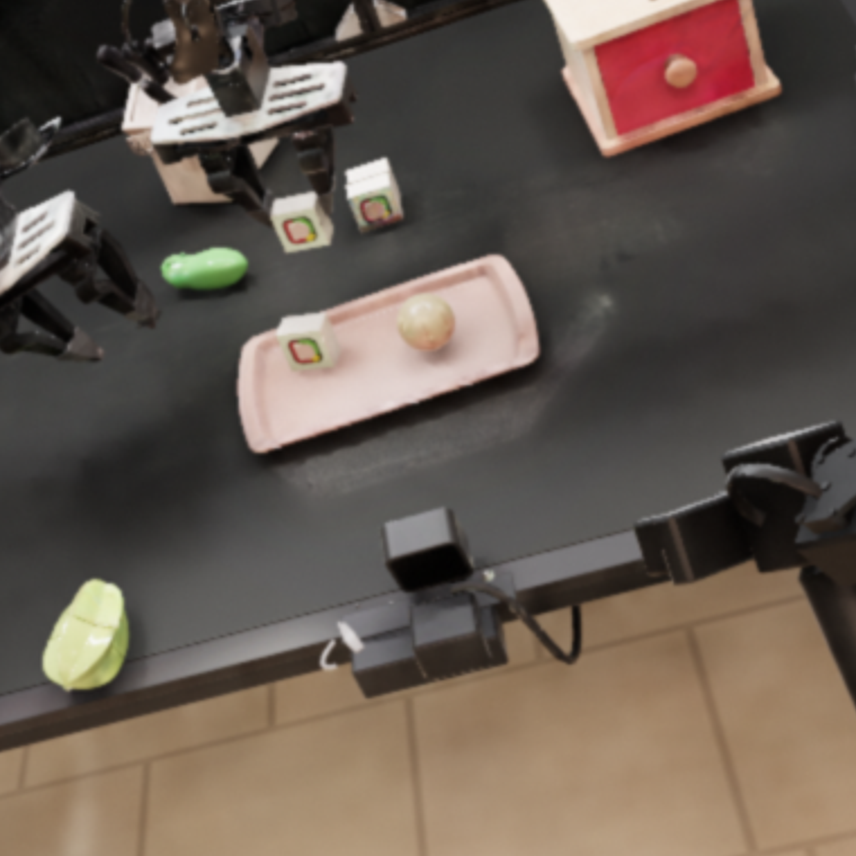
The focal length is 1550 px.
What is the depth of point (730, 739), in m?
1.689
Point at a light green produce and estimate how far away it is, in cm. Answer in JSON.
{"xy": [97, 611], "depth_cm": 99.8}
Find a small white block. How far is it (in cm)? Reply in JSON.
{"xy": [298, 230], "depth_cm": 116.8}
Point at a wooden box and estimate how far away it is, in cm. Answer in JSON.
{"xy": [652, 57], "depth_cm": 121.0}
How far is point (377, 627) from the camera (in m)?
0.950
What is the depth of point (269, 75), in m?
1.116
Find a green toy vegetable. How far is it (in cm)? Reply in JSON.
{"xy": [199, 264], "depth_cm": 128.9}
